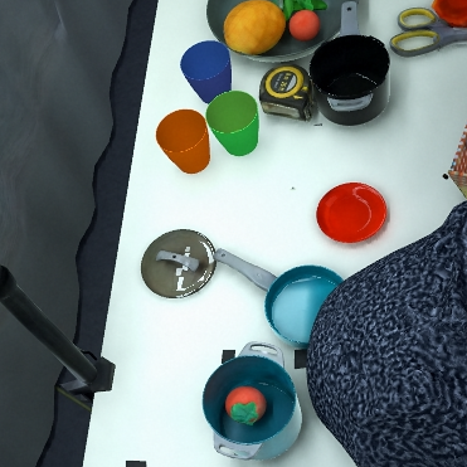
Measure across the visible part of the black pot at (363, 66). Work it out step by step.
Actual size ~ 19.5 cm
Edge pixels: (349, 1), (349, 125)
Size in pixels = 125 - 1 = 124 px
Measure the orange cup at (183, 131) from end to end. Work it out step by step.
Actual size ~ 9.4 cm
Edge pixels: (183, 109), (183, 172)
Size in pixels = 172 - 109 = 63 px
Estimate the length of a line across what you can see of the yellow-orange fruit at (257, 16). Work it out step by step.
Actual size ~ 8.1 cm
Edge pixels: (243, 2), (280, 38)
Size in pixels = sqrt((280 - 243)**2 + (38 - 2)**2) = 52 px
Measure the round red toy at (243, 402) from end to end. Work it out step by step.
Actual size ~ 4.8 cm
Edge pixels: (229, 393), (261, 415)
Size in pixels = sqrt((261 - 229)**2 + (415 - 393)**2) = 39 px
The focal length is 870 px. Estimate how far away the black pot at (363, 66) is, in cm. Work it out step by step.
Depth = focal length * actual size / size in pixels = 870 * 19.5 / 124 = 136.8 cm
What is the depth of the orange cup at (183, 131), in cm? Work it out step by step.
Depth = focal length * actual size / size in pixels = 870 * 9.4 / 63 = 129.8 cm
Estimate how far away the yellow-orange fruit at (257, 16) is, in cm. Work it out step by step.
Depth = focal length * actual size / size in pixels = 870 * 8.1 / 52 = 135.5 cm
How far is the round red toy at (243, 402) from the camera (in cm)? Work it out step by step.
Depth = focal length * actual size / size in pixels = 870 * 4.8 / 39 = 107.1 cm
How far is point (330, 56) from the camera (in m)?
1.294
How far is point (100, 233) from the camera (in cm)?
228.8
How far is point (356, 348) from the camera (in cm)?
99.1
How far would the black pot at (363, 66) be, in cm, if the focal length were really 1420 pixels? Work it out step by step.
Depth = focal length * actual size / size in pixels = 1420 * 19.5 / 124 = 223.3 cm
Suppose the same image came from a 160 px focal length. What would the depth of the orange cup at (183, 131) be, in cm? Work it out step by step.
Depth = focal length * actual size / size in pixels = 160 * 9.4 / 63 = 23.9 cm
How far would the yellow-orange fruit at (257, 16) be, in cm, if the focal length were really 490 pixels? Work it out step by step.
Depth = focal length * actual size / size in pixels = 490 * 8.1 / 52 = 76.3 cm
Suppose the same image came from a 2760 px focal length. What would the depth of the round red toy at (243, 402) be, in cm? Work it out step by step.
Depth = focal length * actual size / size in pixels = 2760 * 4.8 / 39 = 339.7 cm
